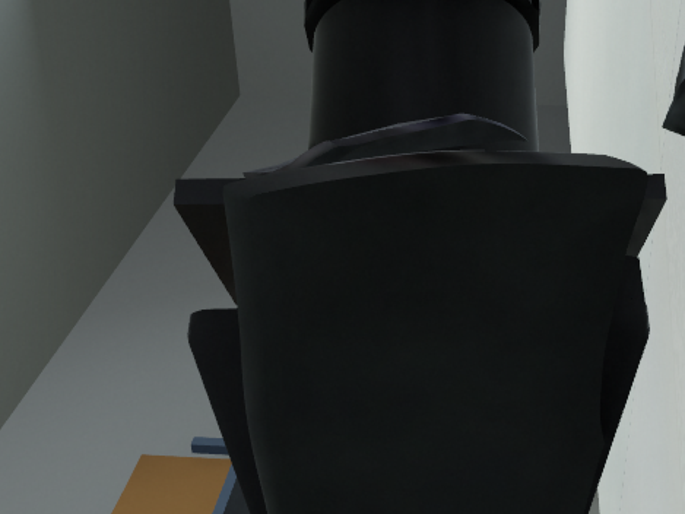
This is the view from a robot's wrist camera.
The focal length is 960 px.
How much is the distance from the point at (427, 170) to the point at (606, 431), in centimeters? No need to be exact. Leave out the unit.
10

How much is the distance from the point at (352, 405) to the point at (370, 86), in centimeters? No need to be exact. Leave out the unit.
10

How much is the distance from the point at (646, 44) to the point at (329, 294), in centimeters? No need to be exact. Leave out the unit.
114

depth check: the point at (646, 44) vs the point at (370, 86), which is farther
point at (646, 44)

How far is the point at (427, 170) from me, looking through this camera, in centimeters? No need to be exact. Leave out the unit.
11

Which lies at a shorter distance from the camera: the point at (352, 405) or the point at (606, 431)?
point at (352, 405)

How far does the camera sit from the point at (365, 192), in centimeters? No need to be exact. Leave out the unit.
11

